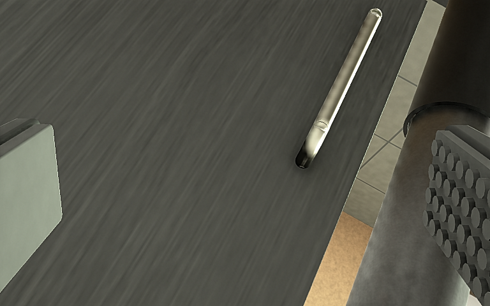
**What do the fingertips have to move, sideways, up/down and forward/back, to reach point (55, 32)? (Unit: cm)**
The move is 13 cm to the left, 1 cm up and 24 cm forward.

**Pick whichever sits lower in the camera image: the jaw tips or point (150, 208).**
In the camera image, point (150, 208) appears lower than the jaw tips.

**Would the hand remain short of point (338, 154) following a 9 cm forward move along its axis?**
yep

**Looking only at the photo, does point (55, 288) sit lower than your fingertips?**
Yep.

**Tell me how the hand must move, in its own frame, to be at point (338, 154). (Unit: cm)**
In the end effector's own frame, reaching point (338, 154) takes a move of 6 cm to the right, 7 cm down and 21 cm forward.

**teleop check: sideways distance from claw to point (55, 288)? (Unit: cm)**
It's 10 cm to the left.

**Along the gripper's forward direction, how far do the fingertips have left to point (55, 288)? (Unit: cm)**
It's 12 cm.

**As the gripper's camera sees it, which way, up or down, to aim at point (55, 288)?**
Direction: down.

